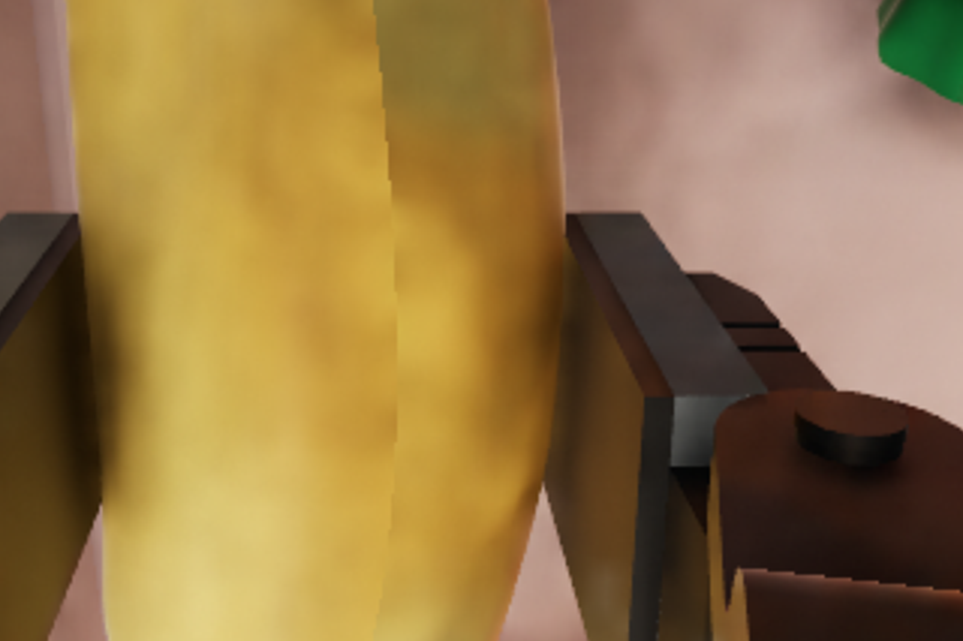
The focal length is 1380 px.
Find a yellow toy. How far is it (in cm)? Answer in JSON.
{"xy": [266, 254], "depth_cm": 8.4}
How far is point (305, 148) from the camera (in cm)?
8.2
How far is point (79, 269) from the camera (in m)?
0.097
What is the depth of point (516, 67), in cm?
8.8
